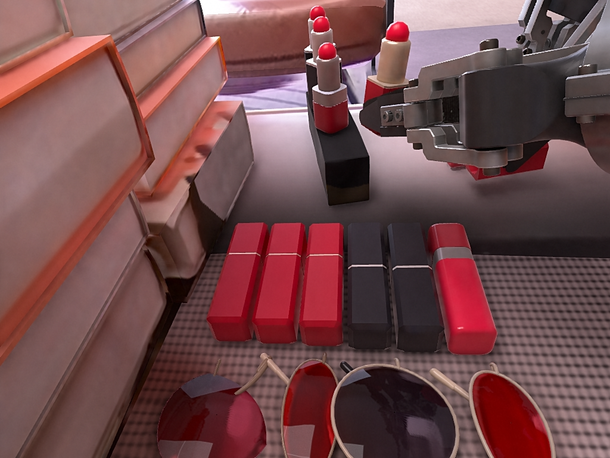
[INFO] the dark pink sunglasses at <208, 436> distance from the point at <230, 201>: 6.7 in
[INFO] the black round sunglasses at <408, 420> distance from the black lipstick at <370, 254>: 3.4 in
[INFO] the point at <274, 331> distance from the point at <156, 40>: 7.8 in
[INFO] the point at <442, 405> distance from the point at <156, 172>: 7.6 in
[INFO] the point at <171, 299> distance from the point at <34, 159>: 5.4 in
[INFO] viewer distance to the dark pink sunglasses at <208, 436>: 7.1 in
